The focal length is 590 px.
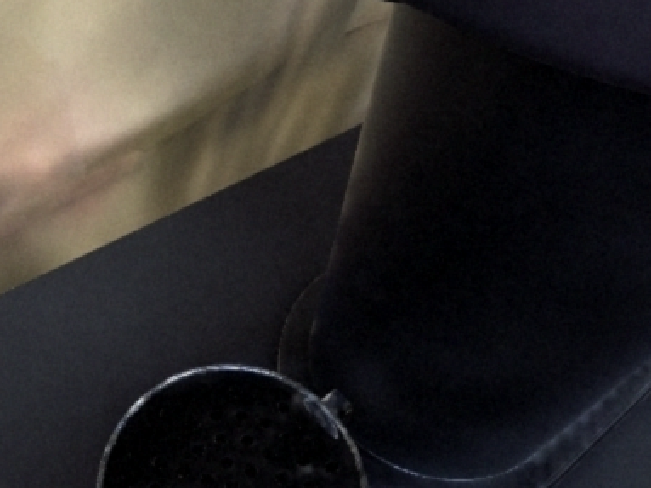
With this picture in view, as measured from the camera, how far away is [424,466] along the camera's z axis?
222 mm

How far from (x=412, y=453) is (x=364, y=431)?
0.060 feet

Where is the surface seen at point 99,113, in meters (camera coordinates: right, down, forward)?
(-0.142, -0.082, 0.357)

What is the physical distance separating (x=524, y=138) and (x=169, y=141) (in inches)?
14.50

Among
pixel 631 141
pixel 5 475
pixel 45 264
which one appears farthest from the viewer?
pixel 45 264

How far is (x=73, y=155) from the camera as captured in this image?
0.37 m

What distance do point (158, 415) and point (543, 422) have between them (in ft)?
0.41

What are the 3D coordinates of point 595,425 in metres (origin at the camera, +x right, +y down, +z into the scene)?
(0.105, 0.074, 0.257)

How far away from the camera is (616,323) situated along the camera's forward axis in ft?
0.48

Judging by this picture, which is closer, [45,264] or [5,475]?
[5,475]

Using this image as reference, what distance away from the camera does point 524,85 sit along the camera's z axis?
0.371 ft

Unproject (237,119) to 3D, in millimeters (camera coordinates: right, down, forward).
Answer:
(-86, -115, 558)

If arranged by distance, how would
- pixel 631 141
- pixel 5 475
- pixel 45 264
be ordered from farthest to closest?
pixel 45 264 → pixel 5 475 → pixel 631 141

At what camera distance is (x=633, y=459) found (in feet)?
0.87

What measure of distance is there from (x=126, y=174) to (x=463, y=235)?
0.34m

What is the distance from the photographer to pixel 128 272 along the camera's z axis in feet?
0.94

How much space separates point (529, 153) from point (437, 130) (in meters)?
0.02

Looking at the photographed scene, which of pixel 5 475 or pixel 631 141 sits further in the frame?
pixel 5 475

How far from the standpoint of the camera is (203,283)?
0.29 meters

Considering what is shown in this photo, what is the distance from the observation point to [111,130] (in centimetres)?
37.5

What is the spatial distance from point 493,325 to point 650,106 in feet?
0.21

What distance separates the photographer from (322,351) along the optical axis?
230 mm
